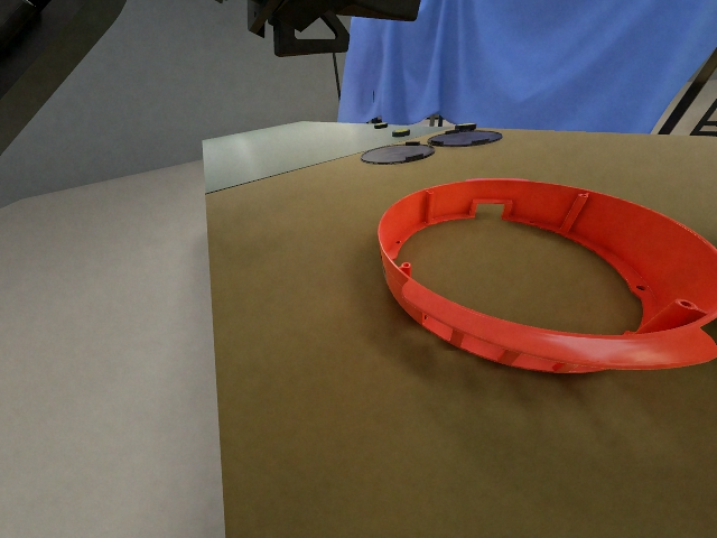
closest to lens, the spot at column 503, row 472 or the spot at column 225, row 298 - the spot at column 503, row 472
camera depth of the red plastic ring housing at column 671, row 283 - 14.9 cm
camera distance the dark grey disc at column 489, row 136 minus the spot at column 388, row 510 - 52.4 cm
